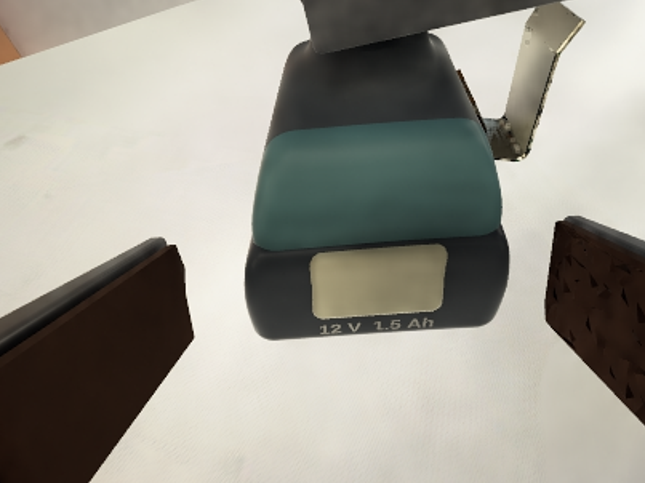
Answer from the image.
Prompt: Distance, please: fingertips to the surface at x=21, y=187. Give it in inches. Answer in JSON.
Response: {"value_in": 10.6}

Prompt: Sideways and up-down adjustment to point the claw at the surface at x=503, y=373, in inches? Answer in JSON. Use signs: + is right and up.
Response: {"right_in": 3.0, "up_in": -3.6}

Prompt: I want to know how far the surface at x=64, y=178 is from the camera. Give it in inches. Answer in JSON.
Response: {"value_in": 9.8}

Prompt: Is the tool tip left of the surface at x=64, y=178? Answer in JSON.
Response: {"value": false}

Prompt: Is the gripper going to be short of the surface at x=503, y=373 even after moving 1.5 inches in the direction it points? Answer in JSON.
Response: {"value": true}

